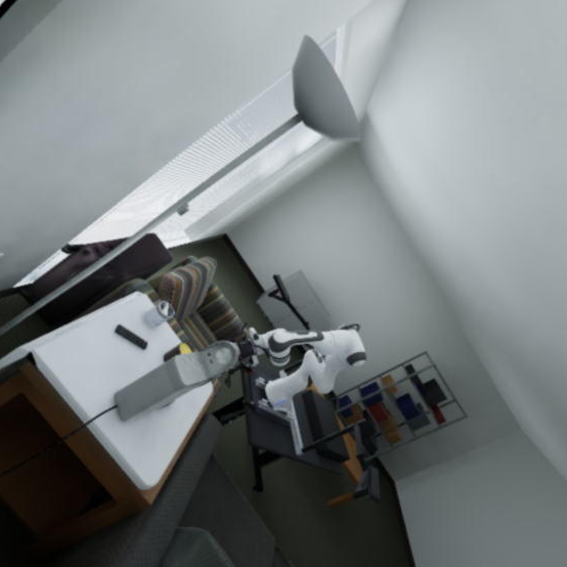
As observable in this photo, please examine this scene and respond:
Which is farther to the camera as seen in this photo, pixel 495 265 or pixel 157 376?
pixel 495 265

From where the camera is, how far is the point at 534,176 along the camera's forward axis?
3.909 feet

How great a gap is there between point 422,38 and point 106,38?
139.1 centimetres

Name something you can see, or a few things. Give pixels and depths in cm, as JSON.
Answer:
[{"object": "gray coffee maker", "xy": [159, 387], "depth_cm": 103.4}]

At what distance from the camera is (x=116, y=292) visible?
1.598 m

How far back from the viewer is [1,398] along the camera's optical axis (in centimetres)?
102.5

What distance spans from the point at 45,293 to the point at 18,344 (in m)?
0.281

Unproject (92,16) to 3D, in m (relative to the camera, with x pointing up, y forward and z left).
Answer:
(0.514, 0.565, 0.366)

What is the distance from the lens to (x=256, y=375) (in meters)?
1.913

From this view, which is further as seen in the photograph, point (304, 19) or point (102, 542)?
point (102, 542)

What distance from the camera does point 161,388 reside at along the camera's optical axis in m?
1.031

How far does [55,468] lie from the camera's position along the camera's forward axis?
4.407 feet

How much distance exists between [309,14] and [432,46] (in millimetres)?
722

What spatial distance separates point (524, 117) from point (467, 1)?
45.0 cm

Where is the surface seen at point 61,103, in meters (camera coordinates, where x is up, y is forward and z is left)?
(0.430, 0.711, 0.527)

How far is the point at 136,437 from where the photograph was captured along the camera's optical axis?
1101 millimetres

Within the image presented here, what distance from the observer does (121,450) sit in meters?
1.031

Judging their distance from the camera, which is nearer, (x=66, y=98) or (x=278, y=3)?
(x=66, y=98)
